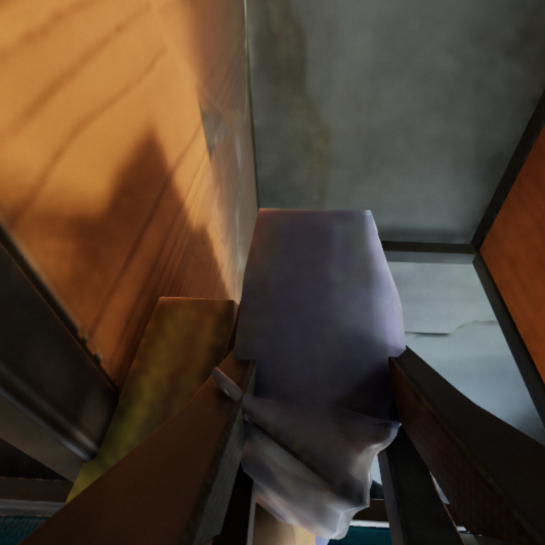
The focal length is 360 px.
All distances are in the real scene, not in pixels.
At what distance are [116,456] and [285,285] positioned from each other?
6.8 cm

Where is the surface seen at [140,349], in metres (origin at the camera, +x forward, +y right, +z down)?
(0.124, -0.045, 0.027)

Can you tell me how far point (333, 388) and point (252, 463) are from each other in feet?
0.070

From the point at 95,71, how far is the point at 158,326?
8.0 cm

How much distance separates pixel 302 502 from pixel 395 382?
0.092 feet

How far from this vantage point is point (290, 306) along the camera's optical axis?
0.081m

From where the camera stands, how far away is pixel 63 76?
8.5 cm

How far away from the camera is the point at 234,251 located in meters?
0.291

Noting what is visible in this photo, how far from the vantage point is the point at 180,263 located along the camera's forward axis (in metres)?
0.166

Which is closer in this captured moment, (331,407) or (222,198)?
(331,407)

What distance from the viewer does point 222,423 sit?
0.052 m

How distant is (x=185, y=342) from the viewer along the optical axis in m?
0.125

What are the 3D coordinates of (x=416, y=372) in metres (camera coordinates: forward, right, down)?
(0.067, 0.028, 0.020)

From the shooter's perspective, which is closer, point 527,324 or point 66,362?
point 66,362

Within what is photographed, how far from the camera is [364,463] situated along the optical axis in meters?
0.051

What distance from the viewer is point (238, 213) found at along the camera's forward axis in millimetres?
305

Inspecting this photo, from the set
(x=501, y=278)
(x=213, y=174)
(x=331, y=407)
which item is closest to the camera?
(x=331, y=407)
